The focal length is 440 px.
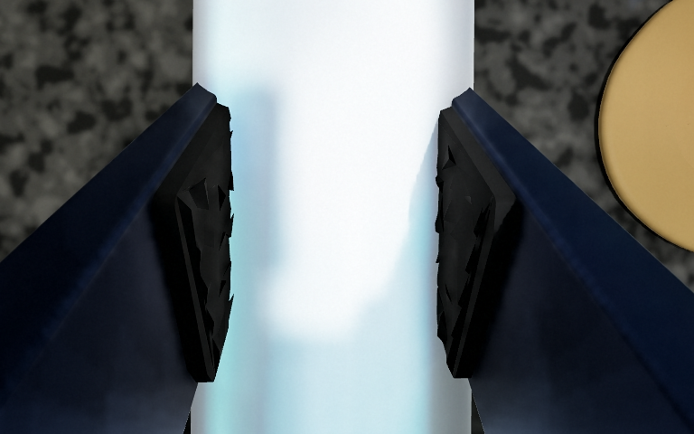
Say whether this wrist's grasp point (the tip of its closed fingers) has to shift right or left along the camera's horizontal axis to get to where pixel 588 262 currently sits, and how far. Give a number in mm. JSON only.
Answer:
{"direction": "right", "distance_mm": 20}

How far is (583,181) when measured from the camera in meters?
0.121

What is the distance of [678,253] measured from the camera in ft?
0.400

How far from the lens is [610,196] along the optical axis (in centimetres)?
12.1

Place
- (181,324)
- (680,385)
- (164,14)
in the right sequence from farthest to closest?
(164,14), (181,324), (680,385)

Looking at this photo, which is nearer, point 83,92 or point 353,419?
point 353,419

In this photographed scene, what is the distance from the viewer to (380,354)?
5.6cm

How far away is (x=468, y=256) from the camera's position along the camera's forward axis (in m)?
0.046

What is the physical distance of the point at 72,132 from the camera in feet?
0.389

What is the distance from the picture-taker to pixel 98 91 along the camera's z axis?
11.8 cm

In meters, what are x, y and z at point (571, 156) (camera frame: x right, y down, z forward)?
(0.061, -0.016, 0.121)

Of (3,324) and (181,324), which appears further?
(181,324)

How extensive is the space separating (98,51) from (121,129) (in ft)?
0.070

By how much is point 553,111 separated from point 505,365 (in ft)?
0.321

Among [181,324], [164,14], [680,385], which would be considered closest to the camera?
[680,385]

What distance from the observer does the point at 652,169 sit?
0.385 ft

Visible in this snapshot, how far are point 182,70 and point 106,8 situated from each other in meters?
0.026

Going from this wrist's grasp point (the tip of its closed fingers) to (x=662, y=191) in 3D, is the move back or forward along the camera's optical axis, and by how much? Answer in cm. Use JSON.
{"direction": "forward", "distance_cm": 2.9}

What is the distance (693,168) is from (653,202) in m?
0.014

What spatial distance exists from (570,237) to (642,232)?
0.358 feet

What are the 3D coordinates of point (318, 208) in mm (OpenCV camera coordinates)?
(-4, -1, 55)

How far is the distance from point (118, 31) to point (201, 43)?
2.79 inches

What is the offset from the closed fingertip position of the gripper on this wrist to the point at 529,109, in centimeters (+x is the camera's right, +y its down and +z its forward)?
(5.2, -1.1, 3.2)

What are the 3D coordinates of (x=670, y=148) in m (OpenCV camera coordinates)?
(0.086, -0.018, 0.117)

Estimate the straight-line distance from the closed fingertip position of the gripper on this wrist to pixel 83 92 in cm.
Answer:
7.6

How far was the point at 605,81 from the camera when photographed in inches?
4.72
